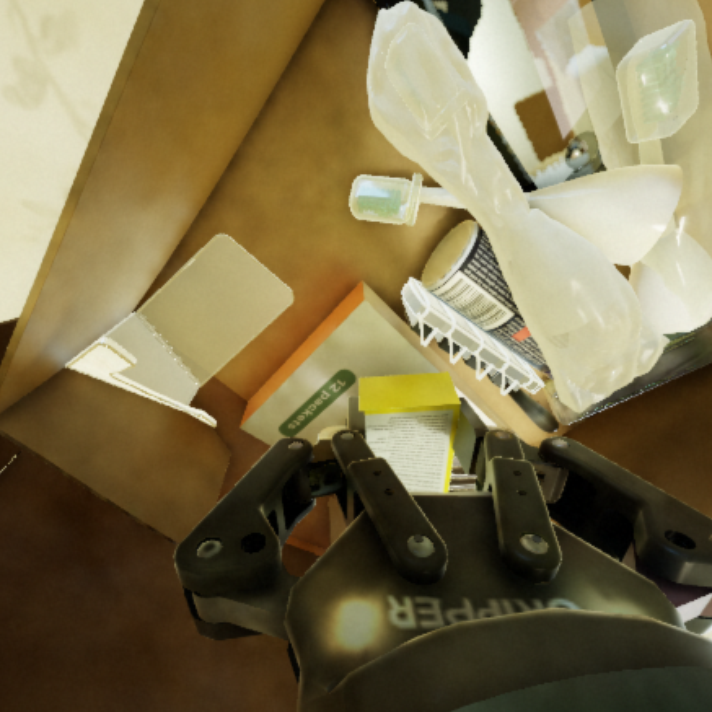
Q1. Looking at this photo, what's the depth of the folded beige panels @ (199,294)? Use m.
A1. ~0.193 m

Q2. Give the depth of the surface at (352,72) relative to the camera. Use m.
A2. ~0.160 m

Q3. Give me the depth of the surface at (189,119). Use m.
A3. ~0.115 m

